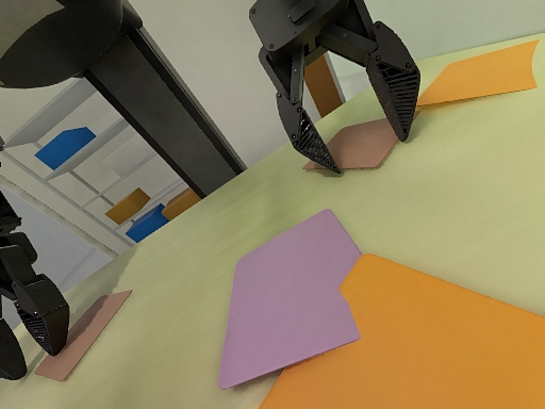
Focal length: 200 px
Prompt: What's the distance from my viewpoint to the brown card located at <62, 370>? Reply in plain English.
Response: It's 21.2 cm away.

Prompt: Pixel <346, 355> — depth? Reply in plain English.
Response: I'd say 8.8 cm.

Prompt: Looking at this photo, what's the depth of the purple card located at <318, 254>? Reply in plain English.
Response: It's roughly 13.8 cm from the lens.

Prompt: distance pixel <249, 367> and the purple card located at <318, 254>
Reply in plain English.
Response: The distance is about 7.5 cm.

